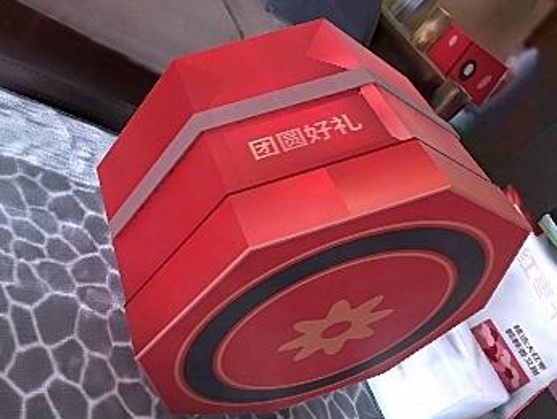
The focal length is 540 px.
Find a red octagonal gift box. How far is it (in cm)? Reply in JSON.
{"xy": [163, 273], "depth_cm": 31.0}
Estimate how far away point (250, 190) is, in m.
0.281
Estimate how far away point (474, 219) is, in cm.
30.6
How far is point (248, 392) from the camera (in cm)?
41.2
